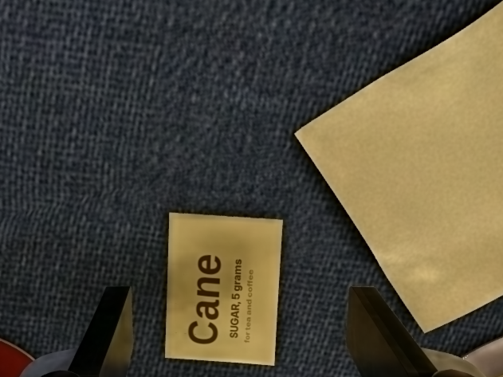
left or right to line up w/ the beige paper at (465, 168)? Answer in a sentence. Relative to my fingers, the beige paper at (465, 168) is on my right.
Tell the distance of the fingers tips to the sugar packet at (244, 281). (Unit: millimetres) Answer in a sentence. The Euclidean distance from the gripper fingertips to the sugar packet at (244, 281) is 35 mm.
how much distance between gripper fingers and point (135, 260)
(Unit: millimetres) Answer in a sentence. Measured from the fingertips, point (135, 260) is 54 mm away.
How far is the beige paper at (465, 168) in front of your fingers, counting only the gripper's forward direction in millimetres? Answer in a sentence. The gripper's remaining advance to be level with the beige paper at (465, 168) is 34 mm.
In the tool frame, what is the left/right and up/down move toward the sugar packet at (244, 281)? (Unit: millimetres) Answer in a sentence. To line the gripper up with the sugar packet at (244, 281) in its own frame, it should move 5 mm right and 11 mm down.
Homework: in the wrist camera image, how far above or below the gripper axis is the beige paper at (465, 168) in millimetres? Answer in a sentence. To line the gripper up with the beige paper at (465, 168) in its own frame, it must move 37 mm up.
